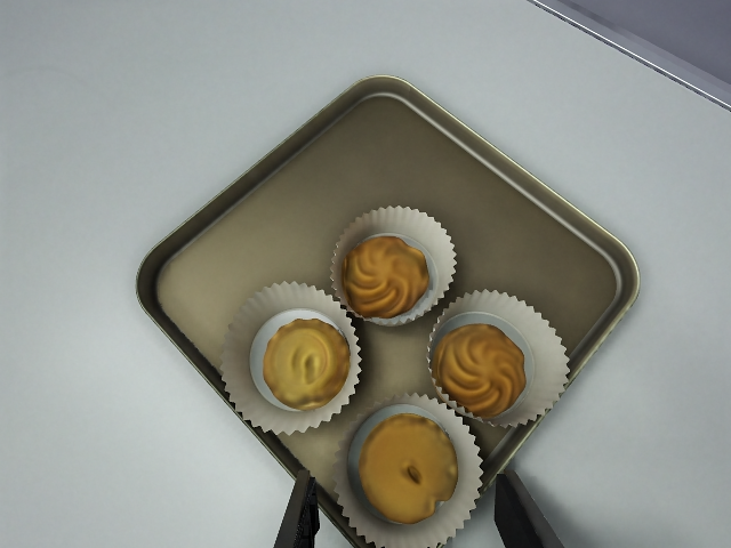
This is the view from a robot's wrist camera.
Estimate the distance that separates the yellow swirl cookie at (311, 347) and the white paper cup at (286, 309).
Just about 2.8 cm.
Distance from the brown swirl cookie at (378, 271) to the golden-brown round cookie at (418, 458)?
Looks like 8.5 cm.
Tell me the distance from the viewpoint to the point at (441, 263).
Its depth is about 20.9 cm.
